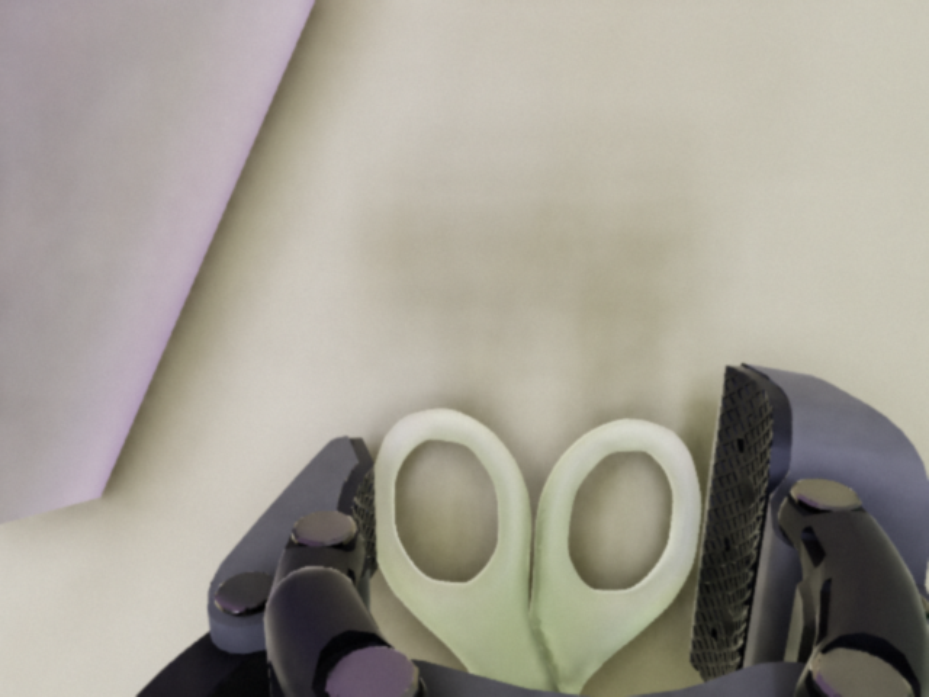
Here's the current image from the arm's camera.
How does the arm need to move the fingertips, in the gripper frame, to reach the spot at (232,7) in millimeters?
left 54 millimetres, up 82 millimetres, forward 11 millimetres
The spot at (190,202) is how far from the camera in millimeters?
149 millimetres
teleop check: sideways distance from claw to the spot at (163,250) in millimeters?
left 70 millimetres
Quick check: fingertips to the spot at (163,250), along the approach axis, how far in millimeters?
7 millimetres
left shift needed to align gripper with the spot at (190,202)?
yes
My hand camera: how far up or down to the spot at (190,202) from my aim in millimeters?
up 48 millimetres
